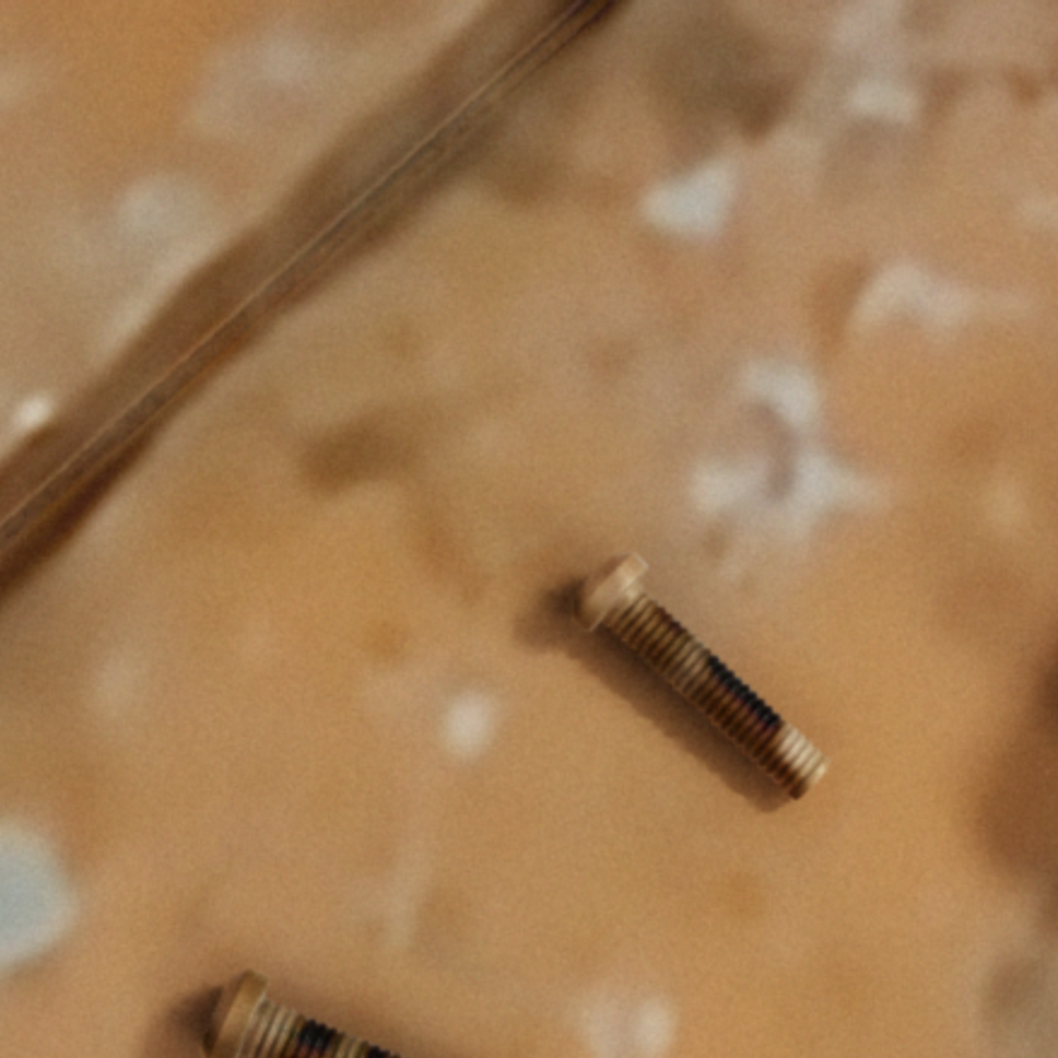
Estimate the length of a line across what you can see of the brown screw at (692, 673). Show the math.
True span ≈ 2.9 cm
Endpoints: (593, 574), (808, 790)
Apparent span = √((808 − 593)² + (790 − 574)²) = 305 px
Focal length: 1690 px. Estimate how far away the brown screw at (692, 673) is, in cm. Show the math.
Depth = focal length × true span ÷ apparent span = 1690 × 2.9 ÷ 305 = 16.1 cm
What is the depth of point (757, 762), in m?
0.162
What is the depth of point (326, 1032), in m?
0.145
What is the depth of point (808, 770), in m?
0.159
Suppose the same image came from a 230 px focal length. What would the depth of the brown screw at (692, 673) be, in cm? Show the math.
Depth = focal length × true span ÷ apparent span = 230 × 2.9 ÷ 305 = 2.2 cm
